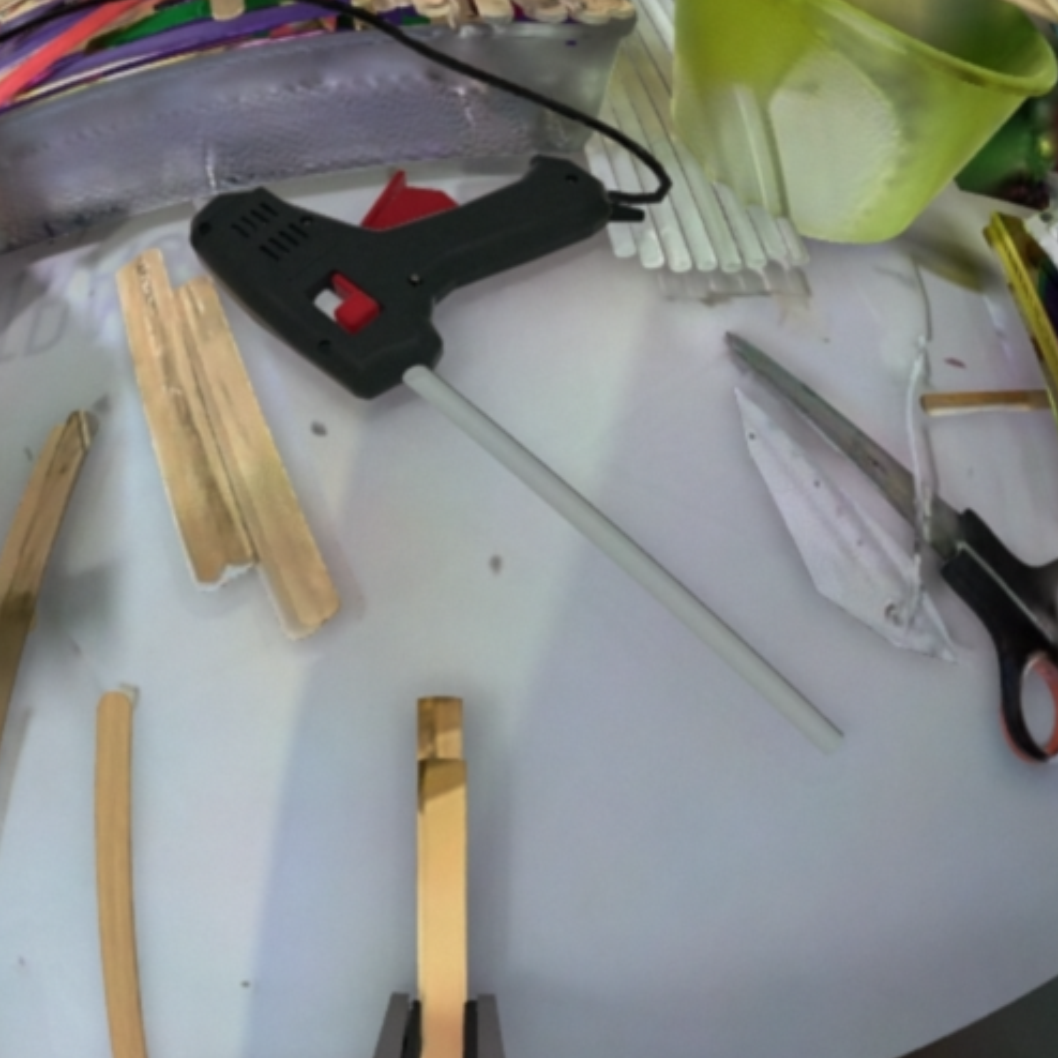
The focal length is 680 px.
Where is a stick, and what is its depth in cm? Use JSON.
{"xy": [433, 722], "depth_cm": 14.8}
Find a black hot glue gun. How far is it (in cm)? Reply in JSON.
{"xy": [307, 262], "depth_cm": 17.7}
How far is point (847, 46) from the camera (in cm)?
12.4
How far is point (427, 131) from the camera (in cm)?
19.9
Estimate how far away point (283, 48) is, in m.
0.153
